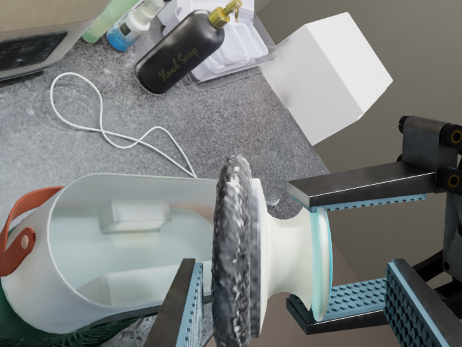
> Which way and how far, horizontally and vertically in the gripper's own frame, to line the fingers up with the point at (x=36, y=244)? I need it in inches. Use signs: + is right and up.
(-5.4, -0.8)
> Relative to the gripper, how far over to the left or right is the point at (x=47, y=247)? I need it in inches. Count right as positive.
-5.1
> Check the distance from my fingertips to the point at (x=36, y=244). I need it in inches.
6.3
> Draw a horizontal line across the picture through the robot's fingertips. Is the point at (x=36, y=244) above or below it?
Above
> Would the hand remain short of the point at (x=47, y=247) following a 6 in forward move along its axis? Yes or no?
No
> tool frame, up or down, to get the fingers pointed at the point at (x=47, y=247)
down
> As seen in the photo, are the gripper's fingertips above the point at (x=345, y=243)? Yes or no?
No
